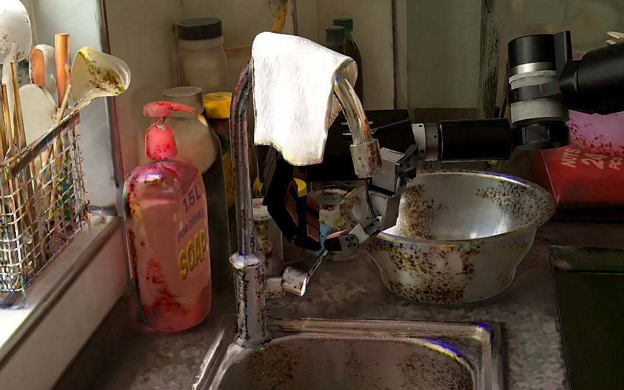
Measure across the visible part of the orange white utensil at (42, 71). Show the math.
Real size ≈ 5.0 cm
Edge pixels: (42, 44), (43, 87)
Size in pixels = √((43 − 42)² + (87 − 44)²) = 43 px
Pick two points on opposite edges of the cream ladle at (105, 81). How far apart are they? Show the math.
Real size ≈ 6.6 cm
Edge pixels: (71, 80), (129, 83)
Size in pixels = √((129 − 71)² + (83 − 80)²) = 58 px
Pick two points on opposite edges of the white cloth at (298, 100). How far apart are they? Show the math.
Real size ≈ 9.9 cm
Edge pixels: (252, 81), (336, 117)
Size in pixels = √((336 − 252)² + (117 − 81)²) = 91 px
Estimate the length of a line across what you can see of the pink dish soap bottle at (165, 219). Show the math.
Real size ≈ 28.5 cm
Edge pixels: (156, 101), (174, 330)
Size in pixels = √((174 − 156)² + (330 − 101)²) = 230 px
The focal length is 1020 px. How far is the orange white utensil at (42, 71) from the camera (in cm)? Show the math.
Distance from the camera = focal length × real size ÷ size in pixels = 1020 × 5.0 ÷ 43 = 118.6 cm
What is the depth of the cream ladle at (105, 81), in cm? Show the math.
Distance from the camera = focal length × real size ÷ size in pixels = 1020 × 6.6 ÷ 58 = 116.1 cm
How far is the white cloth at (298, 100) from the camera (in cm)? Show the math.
Distance from the camera = focal length × real size ÷ size in pixels = 1020 × 9.9 ÷ 91 = 111.0 cm
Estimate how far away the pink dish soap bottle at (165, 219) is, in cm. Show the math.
Distance from the camera = focal length × real size ÷ size in pixels = 1020 × 28.5 ÷ 230 = 126.4 cm
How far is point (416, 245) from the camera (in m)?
1.261
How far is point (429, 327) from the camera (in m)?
1.262
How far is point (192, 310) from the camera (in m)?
1.271
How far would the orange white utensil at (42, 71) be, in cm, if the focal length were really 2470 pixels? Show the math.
Distance from the camera = focal length × real size ÷ size in pixels = 2470 × 5.0 ÷ 43 = 287.2 cm
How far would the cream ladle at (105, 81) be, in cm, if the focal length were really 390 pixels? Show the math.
Distance from the camera = focal length × real size ÷ size in pixels = 390 × 6.6 ÷ 58 = 44.4 cm
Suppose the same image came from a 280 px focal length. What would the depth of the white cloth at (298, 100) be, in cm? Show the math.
Distance from the camera = focal length × real size ÷ size in pixels = 280 × 9.9 ÷ 91 = 30.5 cm
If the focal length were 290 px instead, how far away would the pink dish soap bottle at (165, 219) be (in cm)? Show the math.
Distance from the camera = focal length × real size ÷ size in pixels = 290 × 28.5 ÷ 230 = 35.9 cm
